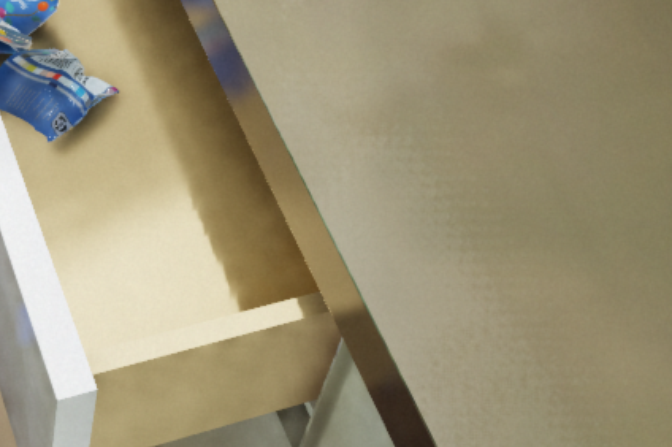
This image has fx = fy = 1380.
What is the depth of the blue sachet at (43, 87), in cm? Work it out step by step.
Actual span ~ 6.0 cm
Endpoints: (7, 58), (82, 118)
Apparent span = sqrt((82 - 7)**2 + (118 - 58)**2) = 96 px
Distance = focal length * actual span / apparent span = 1380 * 6.0 / 96 = 86.2 cm
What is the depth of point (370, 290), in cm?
61.3
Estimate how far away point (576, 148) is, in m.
0.677
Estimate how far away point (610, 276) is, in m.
0.630
